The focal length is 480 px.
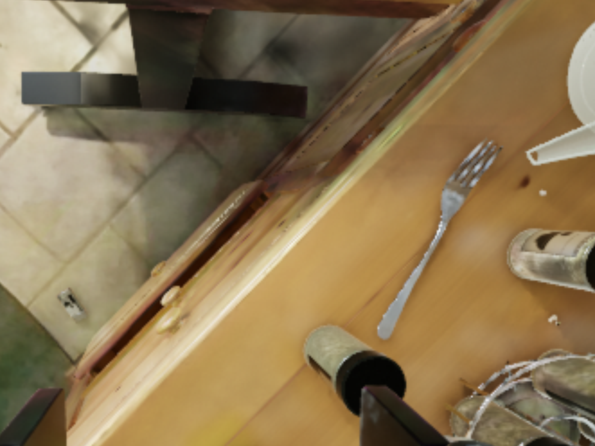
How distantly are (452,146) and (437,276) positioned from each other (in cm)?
10.8

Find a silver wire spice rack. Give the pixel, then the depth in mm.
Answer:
(561, 427), 470 mm

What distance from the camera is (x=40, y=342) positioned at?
3.704 ft

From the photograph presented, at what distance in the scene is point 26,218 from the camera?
112.0cm

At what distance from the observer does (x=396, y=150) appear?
42.7 centimetres

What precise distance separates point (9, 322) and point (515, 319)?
1147mm

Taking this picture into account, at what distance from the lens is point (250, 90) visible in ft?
3.750

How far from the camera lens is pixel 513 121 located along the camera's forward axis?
455 mm

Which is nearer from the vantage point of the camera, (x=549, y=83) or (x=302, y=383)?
(x=302, y=383)

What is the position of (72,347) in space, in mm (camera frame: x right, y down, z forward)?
(-603, 336, 1161)

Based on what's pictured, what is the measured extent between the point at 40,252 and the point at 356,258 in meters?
1.009

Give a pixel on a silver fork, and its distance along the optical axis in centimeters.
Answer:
[455, 189], 44.2 centimeters

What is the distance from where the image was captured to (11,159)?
1108 mm

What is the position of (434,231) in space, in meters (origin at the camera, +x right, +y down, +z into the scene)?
(0.108, 0.010, 0.439)

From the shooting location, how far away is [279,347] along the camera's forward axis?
15.89 inches

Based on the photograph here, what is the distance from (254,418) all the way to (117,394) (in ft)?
0.724

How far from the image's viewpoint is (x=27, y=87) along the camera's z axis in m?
1.016
